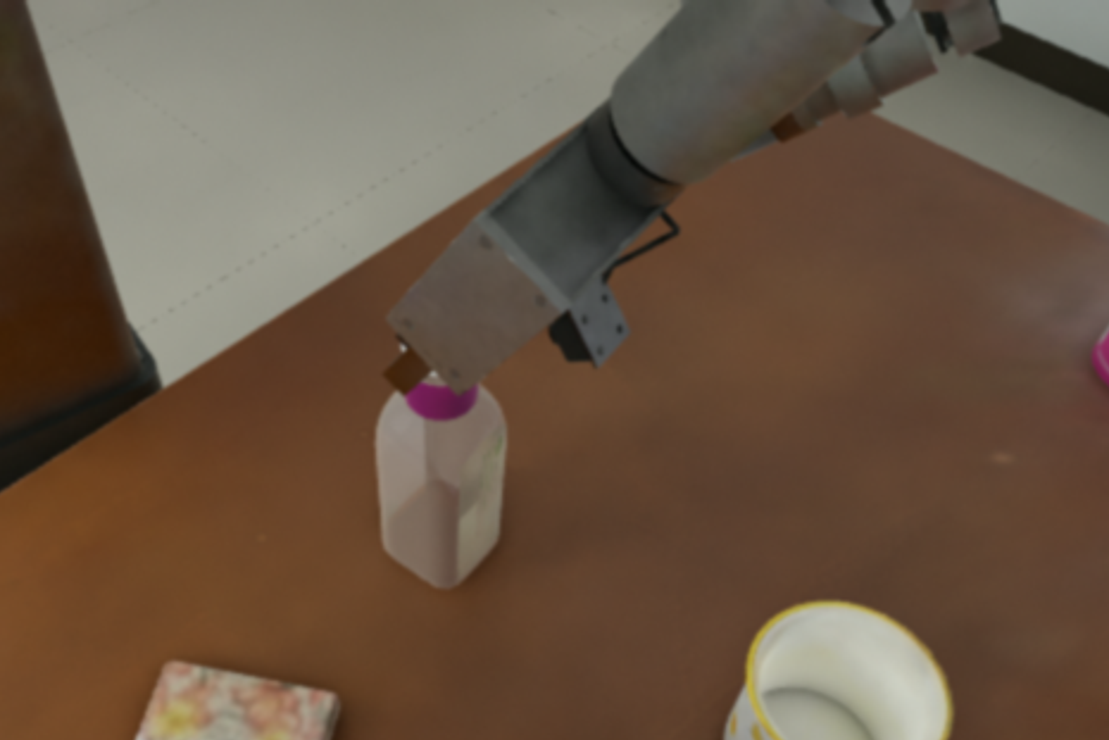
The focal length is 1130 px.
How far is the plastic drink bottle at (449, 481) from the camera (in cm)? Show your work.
Actual span ≈ 7.1 cm
Edge pixels: (378, 481), (502, 481)
Span in the image = 502 − 378 = 124 px
Distance from the camera = focal length × actual span ÷ span in the image = 1130 × 7.1 ÷ 124 = 64.7 cm
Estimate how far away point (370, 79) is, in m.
2.273
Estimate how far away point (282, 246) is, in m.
1.983
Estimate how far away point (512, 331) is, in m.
0.401
